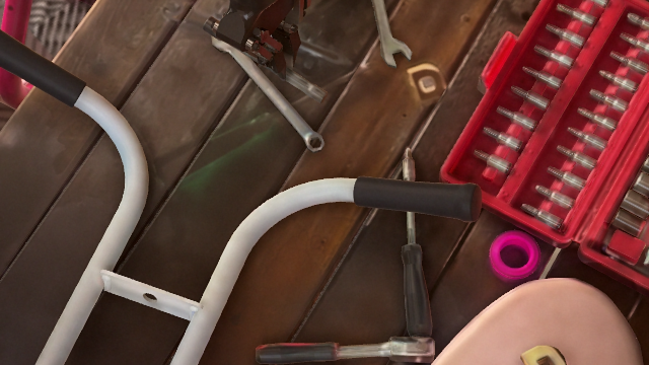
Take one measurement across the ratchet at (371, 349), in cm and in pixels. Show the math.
Physical span: about 14.6 cm
Opposite edges: (255, 350), (434, 349)
Span in the image = sqrt((434 - 255)^2 + (350 - 349)^2) = 179 px
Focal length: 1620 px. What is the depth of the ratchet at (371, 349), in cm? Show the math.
Distance from the camera = focal length * physical span / span in the image = 1620 * 14.6 / 179 = 132.1 cm
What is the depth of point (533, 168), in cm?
139.1
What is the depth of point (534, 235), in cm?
137.4
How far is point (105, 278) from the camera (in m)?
1.316
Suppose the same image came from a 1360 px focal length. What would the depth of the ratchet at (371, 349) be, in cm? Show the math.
Distance from the camera = focal length * physical span / span in the image = 1360 * 14.6 / 179 = 110.9 cm
